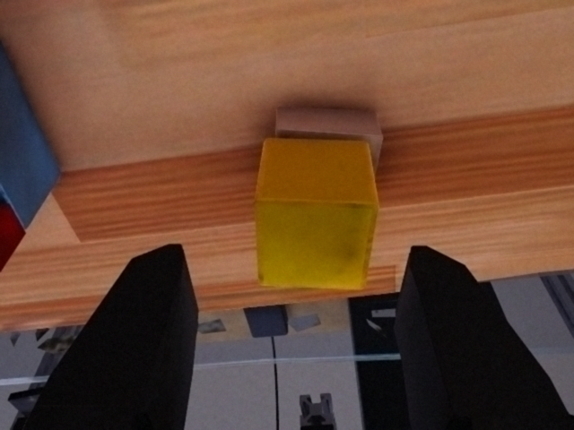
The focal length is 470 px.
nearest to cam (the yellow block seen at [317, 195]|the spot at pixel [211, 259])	yellow block seen at [317, 195]
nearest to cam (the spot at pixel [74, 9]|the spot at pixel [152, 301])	spot at pixel [152, 301]
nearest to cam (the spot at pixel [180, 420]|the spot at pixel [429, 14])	spot at pixel [180, 420]
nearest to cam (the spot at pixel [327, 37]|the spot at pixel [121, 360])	spot at pixel [121, 360]
